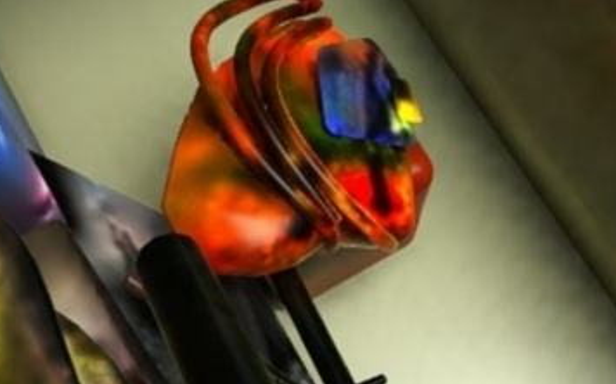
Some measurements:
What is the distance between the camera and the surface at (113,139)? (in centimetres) Estimated at 38.5 cm.
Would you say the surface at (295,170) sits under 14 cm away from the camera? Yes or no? No.
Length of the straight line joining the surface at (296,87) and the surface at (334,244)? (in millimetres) That's roughly 56 mm.
